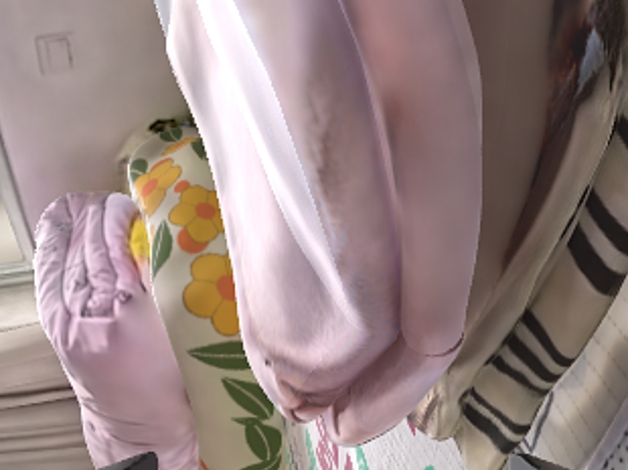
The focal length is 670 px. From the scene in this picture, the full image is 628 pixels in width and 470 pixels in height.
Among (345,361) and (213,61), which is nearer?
(345,361)

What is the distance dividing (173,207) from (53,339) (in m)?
0.312

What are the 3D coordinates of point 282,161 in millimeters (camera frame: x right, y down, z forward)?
(-9, -21, 188)

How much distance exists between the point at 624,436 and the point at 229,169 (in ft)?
0.724

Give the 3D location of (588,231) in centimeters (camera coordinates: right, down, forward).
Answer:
(9.5, 0.1, 22.0)

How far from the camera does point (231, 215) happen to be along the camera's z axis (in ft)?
1.136

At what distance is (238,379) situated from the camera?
1135mm

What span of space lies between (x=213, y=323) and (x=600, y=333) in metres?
0.876

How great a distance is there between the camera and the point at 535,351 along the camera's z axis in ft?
0.872

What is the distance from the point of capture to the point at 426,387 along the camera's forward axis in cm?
23.3

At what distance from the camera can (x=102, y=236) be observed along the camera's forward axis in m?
1.197

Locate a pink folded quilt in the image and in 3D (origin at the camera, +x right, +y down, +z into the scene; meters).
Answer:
(116, 410), at (-0.350, 0.318, 1.145)

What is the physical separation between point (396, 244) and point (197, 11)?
0.234 m

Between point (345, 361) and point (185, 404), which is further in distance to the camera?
point (185, 404)

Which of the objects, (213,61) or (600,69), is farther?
(213,61)

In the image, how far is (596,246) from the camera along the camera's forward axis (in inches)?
8.51

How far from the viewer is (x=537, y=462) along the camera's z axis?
0.495 ft

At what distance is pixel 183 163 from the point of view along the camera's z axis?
48.77 inches
